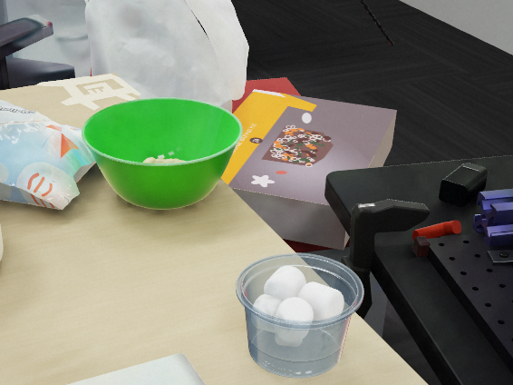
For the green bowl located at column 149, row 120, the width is 5.3 in.
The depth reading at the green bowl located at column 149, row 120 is 37.2 in.
